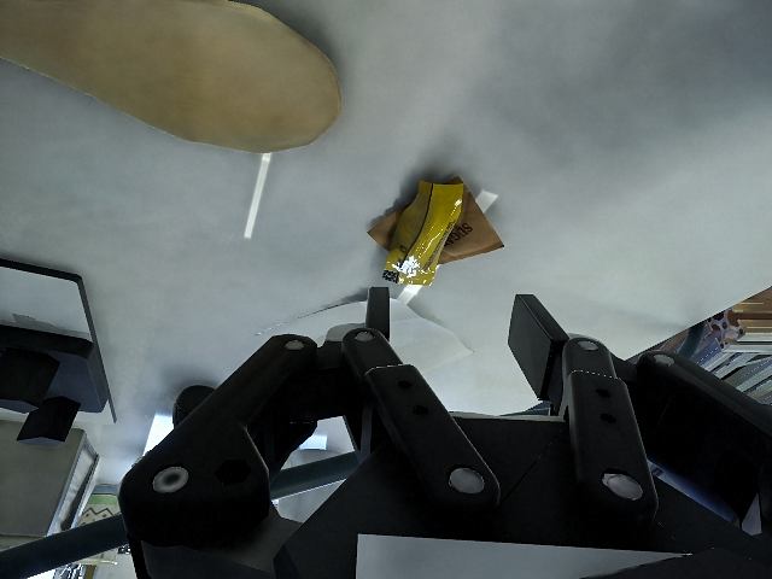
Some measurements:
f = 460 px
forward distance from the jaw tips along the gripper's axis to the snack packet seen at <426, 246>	5 centimeters.
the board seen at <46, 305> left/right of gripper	Left.
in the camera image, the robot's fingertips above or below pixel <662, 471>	Above.
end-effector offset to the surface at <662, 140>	9 centimeters to the right, then 6 centimeters up, then 4 centimeters forward.
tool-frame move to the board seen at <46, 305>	24 centimeters to the left, then 5 centimeters down, then 11 centimeters forward.
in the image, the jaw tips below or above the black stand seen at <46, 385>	Above.
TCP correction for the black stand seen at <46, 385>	26 centimeters to the left, then 11 centimeters down.
